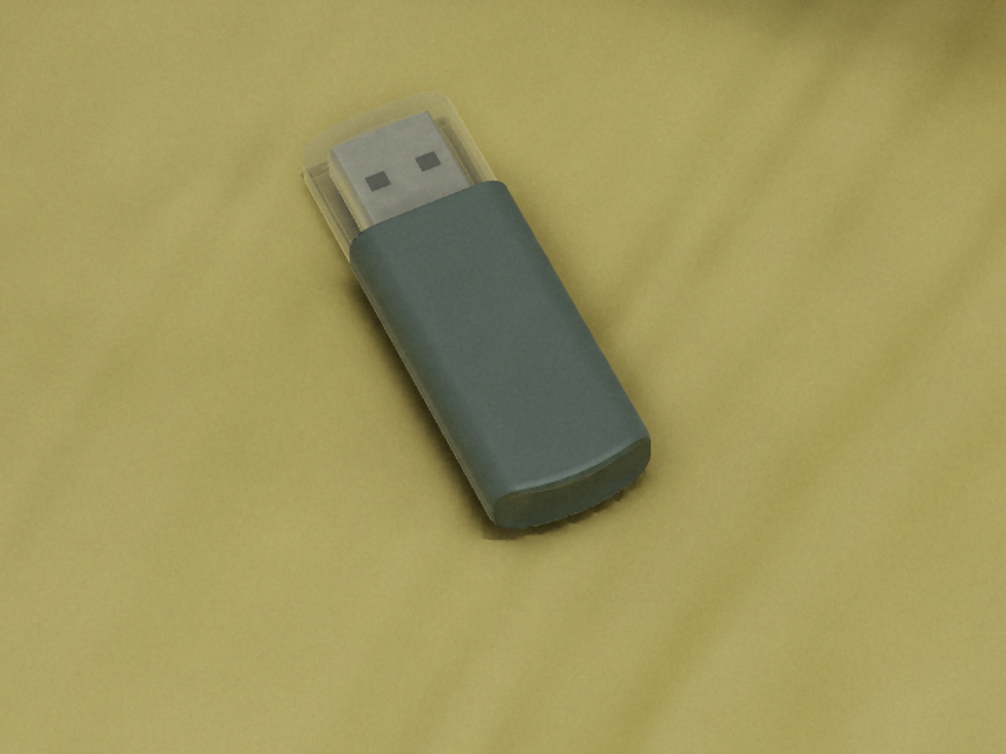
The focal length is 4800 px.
Input: will need to grip the blue-gray usb drive at (543,426), how wide is it
In centimeters, please. Answer in JSON.
Output: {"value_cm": 1.9}
Input: Camera-to-blue-gray usb drive at (543,426) range in centimeters? Answer in JSON.
Output: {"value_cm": 50.1}
